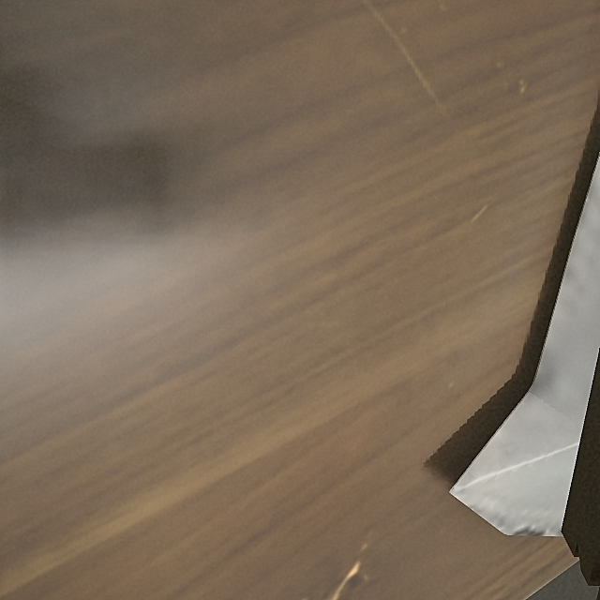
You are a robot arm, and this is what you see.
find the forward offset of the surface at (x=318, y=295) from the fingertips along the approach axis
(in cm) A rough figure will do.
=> Something like 11 cm.
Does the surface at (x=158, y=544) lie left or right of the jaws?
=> For the surface at (x=158, y=544), it's left.
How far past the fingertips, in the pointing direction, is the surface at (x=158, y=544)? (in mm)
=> Looks like 80 mm.
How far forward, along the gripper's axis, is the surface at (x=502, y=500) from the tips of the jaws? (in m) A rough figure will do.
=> Approximately 0.11 m.
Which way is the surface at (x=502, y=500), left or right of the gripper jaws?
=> That's right.
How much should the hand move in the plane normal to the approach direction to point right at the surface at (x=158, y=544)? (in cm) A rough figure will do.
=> The gripper should go 3 cm to the left and 8 cm down.
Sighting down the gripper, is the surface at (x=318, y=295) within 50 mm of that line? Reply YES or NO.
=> YES
